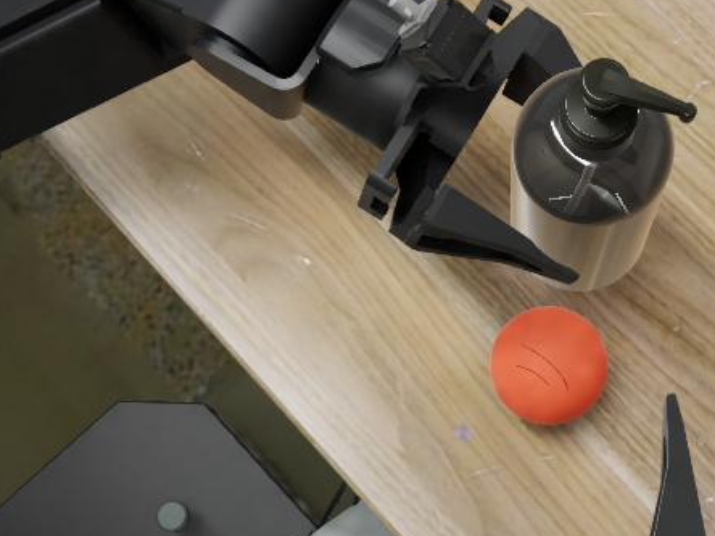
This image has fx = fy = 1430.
Q: what depth is pixel column 300, row 469 at
Reply in plain English.
A: It's roughly 1639 mm from the lens.
Q: How far is pixel column 264, row 435 from pixel column 654, row 366? Reply in plain English.
A: Around 937 mm, point to point.
Q: Estimate depth: pixel column 240, row 255. Reply in plain English.
A: 798 mm.
